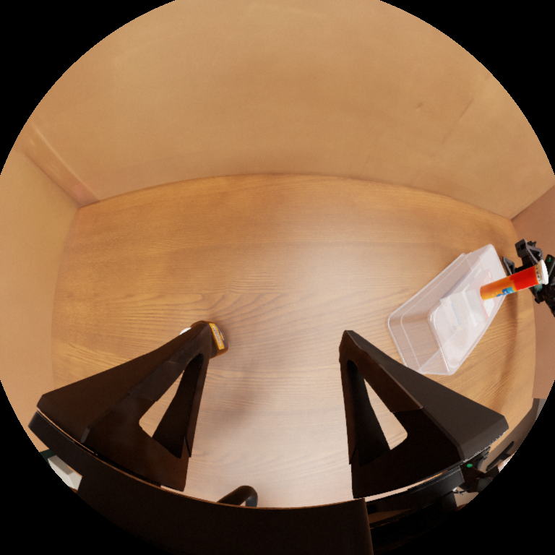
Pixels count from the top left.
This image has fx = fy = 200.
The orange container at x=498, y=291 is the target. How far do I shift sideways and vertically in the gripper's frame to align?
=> In the gripper frame, pointing the fingers straight at the orange container at x=498, y=291 calls for a shift of 35.0 cm right and 3.4 cm down.
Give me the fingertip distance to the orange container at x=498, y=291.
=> 36.3 cm from the fingertips.
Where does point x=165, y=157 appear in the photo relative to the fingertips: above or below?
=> Point x=165, y=157 appears above the fingertips in the photo.
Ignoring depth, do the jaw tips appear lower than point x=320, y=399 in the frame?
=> No.
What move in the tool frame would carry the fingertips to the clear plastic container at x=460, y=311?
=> Move the gripper 27.9 cm right, 7.6 cm down and 10.5 cm forward.
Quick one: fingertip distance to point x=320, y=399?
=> 25.4 cm in a straight line.
